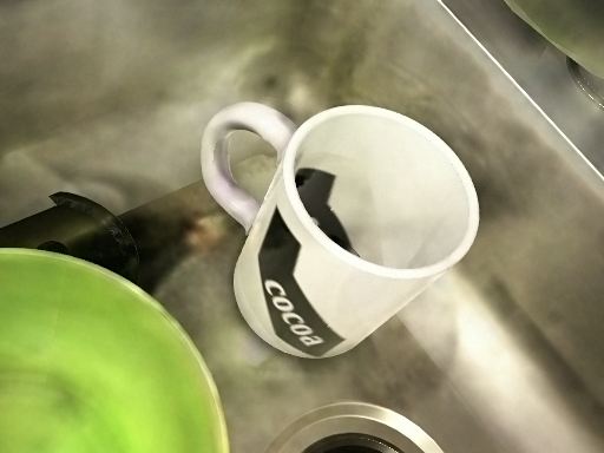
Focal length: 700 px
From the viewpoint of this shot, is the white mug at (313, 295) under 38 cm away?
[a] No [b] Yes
b
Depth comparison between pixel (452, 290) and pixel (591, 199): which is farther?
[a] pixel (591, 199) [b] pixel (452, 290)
b
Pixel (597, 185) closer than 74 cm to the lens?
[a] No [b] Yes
b
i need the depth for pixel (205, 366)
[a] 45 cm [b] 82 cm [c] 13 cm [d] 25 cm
d
